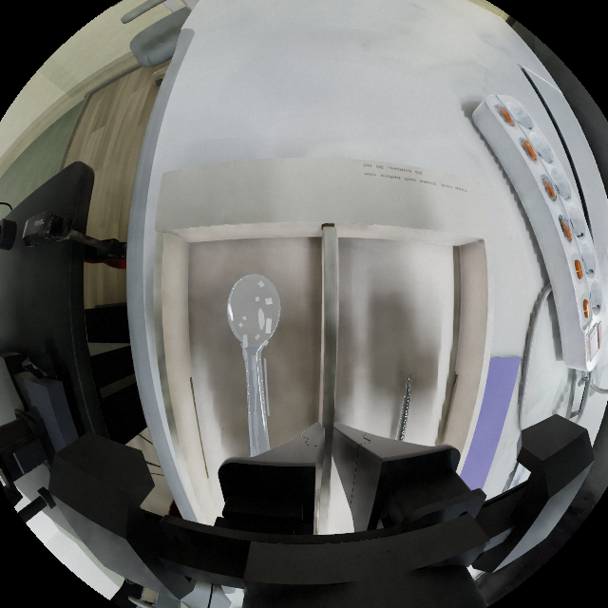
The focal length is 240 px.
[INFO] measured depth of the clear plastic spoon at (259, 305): 130mm
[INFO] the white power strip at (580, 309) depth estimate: 127mm
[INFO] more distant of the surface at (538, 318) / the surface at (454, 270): the surface at (538, 318)
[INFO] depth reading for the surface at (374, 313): 133mm
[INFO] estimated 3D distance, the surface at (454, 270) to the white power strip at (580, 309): 179mm
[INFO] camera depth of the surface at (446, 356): 134mm
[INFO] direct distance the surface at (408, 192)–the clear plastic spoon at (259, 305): 97mm
